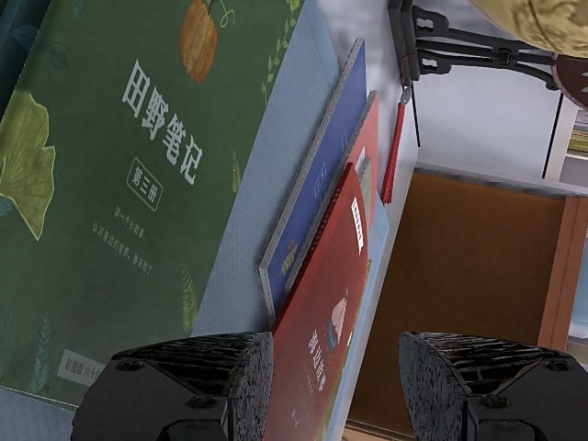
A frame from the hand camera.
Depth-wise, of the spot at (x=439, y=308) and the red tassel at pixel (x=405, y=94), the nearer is the red tassel at pixel (x=405, y=94).
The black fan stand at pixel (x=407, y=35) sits 778 mm from the camera.
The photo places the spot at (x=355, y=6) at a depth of 631 mm.
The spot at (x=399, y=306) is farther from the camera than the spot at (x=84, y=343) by 837 mm.
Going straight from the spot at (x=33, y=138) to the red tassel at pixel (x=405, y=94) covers 667 mm.
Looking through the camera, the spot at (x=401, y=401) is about 1049 mm away.
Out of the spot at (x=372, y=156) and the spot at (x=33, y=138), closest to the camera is the spot at (x=33, y=138).
